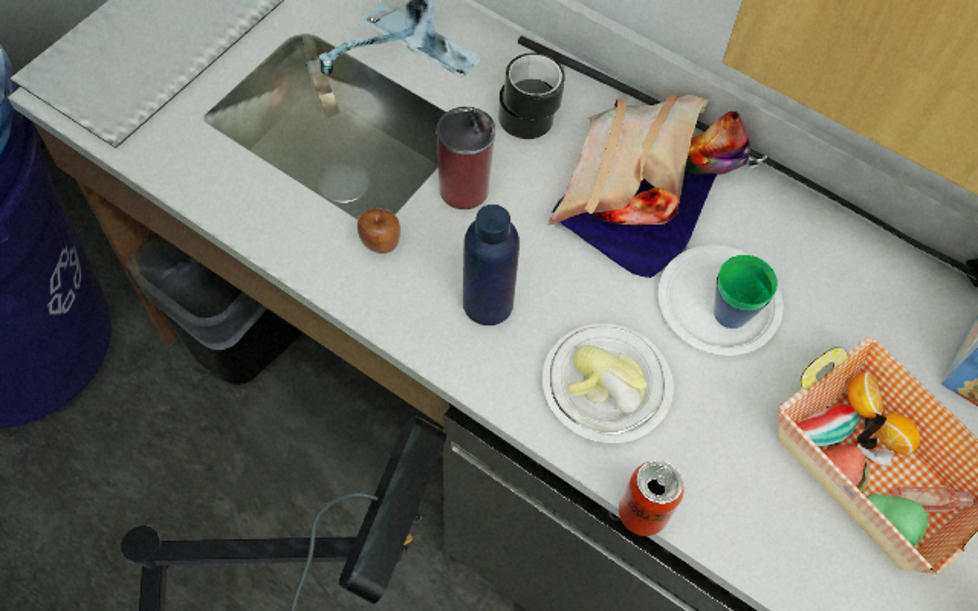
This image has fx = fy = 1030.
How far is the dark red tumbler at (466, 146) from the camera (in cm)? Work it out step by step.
Actual size ≈ 15.8 cm
Edge pixels: (466, 106), (466, 209)
Size in the image = 209 − 106 = 103 px
Distance from the camera = focal length × actual size ÷ size in the image = 1030 × 15.8 ÷ 103 = 158.0 cm
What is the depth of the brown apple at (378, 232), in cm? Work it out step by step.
Actual size ≈ 6.6 cm
Edge pixels: (378, 207), (378, 253)
Size in the image = 253 − 207 = 46 px
Distance from the camera = focal length × actual size ÷ size in the image = 1030 × 6.6 ÷ 46 = 147.8 cm
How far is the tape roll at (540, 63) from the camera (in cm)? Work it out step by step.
Actual size ≈ 10.3 cm
Edge pixels: (529, 119), (538, 53)
Size in the image = √((538 − 529)² + (119 − 53)²) = 67 px
Distance from the camera = focal length × actual size ÷ size in the image = 1030 × 10.3 ÷ 67 = 158.3 cm
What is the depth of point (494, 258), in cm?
130.8
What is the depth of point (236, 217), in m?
1.54
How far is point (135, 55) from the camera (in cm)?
167.8
